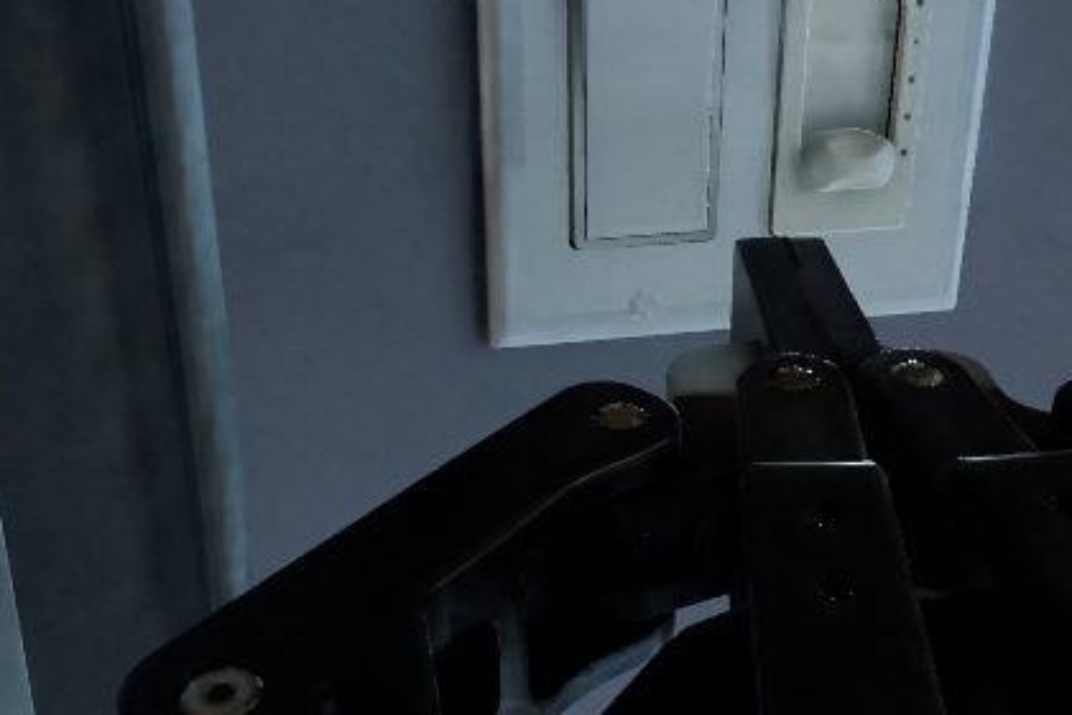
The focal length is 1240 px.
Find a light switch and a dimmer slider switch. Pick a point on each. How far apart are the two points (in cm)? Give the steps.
Light switch: pixel (657, 6), depth ≈ 25.2 cm
Dimmer slider switch: pixel (820, 164), depth ≈ 27.1 cm
Offset in the image plane ≈ 4.6 cm
Depth offset = 27.1 - 25.2 = 1.9 cm
Straight-line distance = sqrt(offset in the image plane^2 + depth offset^2) = sqrt(4.6^2 + 1.9^2) = 5.0 cm
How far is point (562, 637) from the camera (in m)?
0.126
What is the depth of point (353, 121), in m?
0.258
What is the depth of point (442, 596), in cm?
9.9
